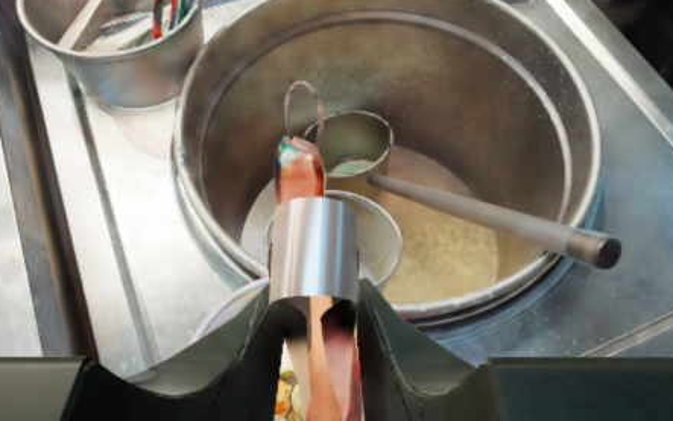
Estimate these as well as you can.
Q1. How much distance separates the camera from the long ladle at pixel (341, 146) (millimeters)? Format: JSON
A1. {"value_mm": 848}

Q2. distance from camera to the spot at pixel (90, 90) (millimeters)? Format: JSON
A2. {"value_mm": 565}

Q3. What's the depth of the spot at pixel (535, 2) in this frame (millimeters)? Format: JSON
A3. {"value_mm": 669}

Q4. If you stretched a string from the long ladle at pixel (341, 146) straight to the spot at pixel (90, 90), how long would it be (millimeters)? Format: JSON
A4. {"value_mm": 390}

Q5. From the camera, how far is the spot at pixel (183, 394) (millimeters)? Format: JSON
A5. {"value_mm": 62}

Q6. For my depth test, please say which of the spot at pixel (23, 250) and the spot at pixel (585, 158) is the farther object. Format: JSON
A6. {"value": "spot at pixel (585, 158)"}

Q7. If I drew a straight line from the spot at pixel (23, 250) to the spot at pixel (183, 394), how long would it be (millimeters)? Format: JSON
A7. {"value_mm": 383}

Q8. How far from the camera would you say the spot at pixel (526, 228) is (millimeters)? Format: JSON
A8. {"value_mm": 449}

